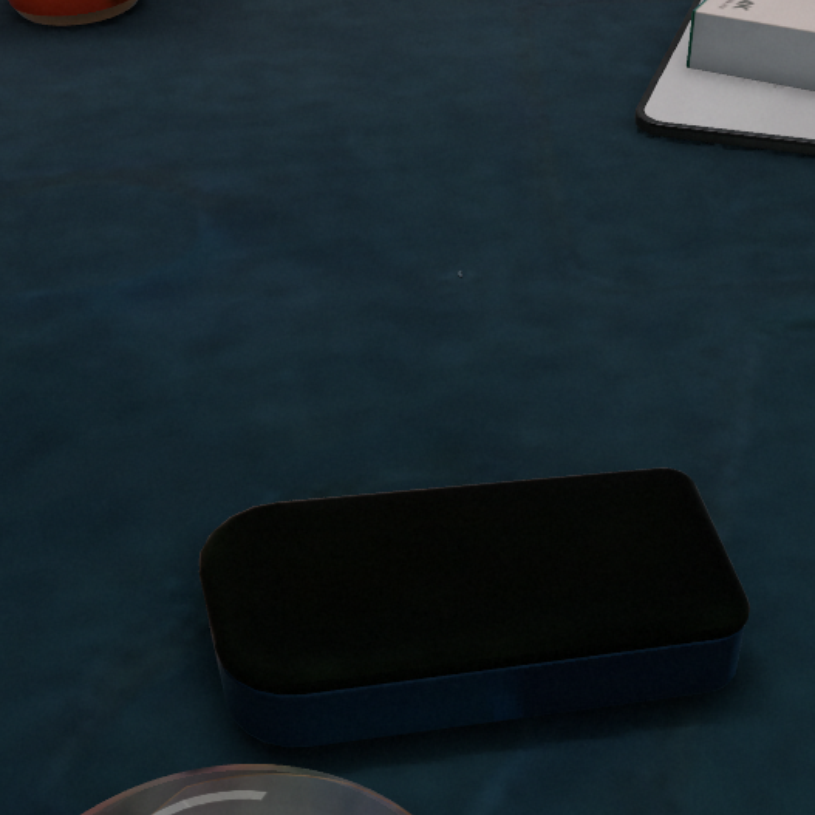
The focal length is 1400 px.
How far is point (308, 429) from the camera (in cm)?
39.2
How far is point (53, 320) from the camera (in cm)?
44.0
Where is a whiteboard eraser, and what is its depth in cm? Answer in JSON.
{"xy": [345, 572], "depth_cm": 31.1}
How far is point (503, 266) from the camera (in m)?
0.454
